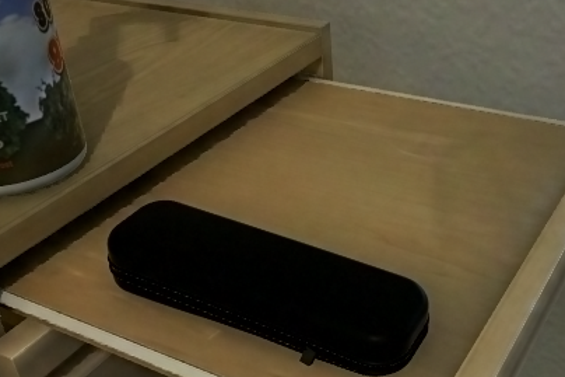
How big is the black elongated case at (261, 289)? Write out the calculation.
Actual size ≈ 17.6 cm
Endpoints: (107, 238), (422, 343)
Size in the image = √((422 − 107)² + (343 − 238)²) = 332 px
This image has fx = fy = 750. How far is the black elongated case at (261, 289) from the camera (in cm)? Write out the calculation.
Depth = focal length × actual size ÷ size in the image = 750 × 17.6 ÷ 332 = 39.8 cm
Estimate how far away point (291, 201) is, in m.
0.49
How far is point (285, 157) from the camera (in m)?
0.55
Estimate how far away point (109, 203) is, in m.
0.50
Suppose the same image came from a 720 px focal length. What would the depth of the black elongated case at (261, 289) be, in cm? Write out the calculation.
Depth = focal length × actual size ÷ size in the image = 720 × 17.6 ÷ 332 = 38.2 cm
